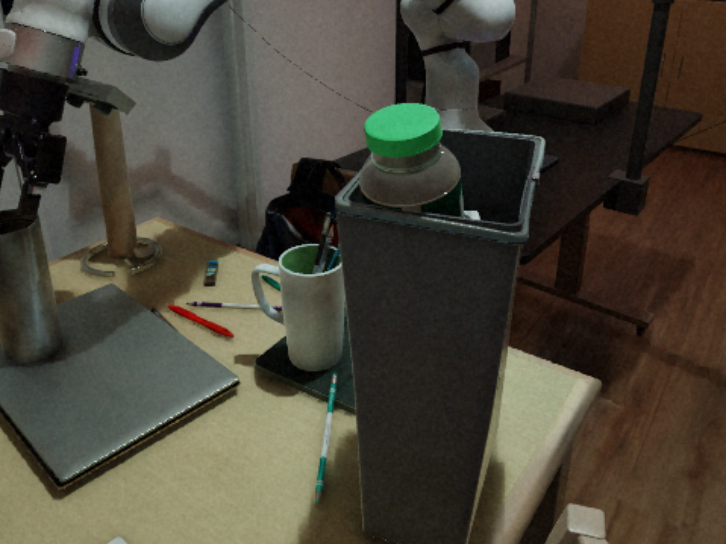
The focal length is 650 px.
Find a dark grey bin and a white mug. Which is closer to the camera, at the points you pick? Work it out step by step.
Dark grey bin: at (450, 385), depth ~ 53.6 cm
White mug: at (317, 317), depth ~ 81.5 cm
Compare the depths: 53.6 < 81.5
Closer to the camera: dark grey bin
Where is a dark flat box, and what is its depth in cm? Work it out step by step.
Location: (573, 102)
Edges: (507, 90), (621, 108)
Span in the image = sqrt((621 - 507)**2 + (108 - 90)**2) = 115 px
True span ~ 35.4 cm
Depth = focal length * true span / span in the image = 650 * 35.4 / 115 = 200.1 cm
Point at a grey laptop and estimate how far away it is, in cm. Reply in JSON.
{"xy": [75, 397], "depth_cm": 79.3}
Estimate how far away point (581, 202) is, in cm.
137.1
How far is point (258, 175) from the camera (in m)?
2.640
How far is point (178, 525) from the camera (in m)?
0.653
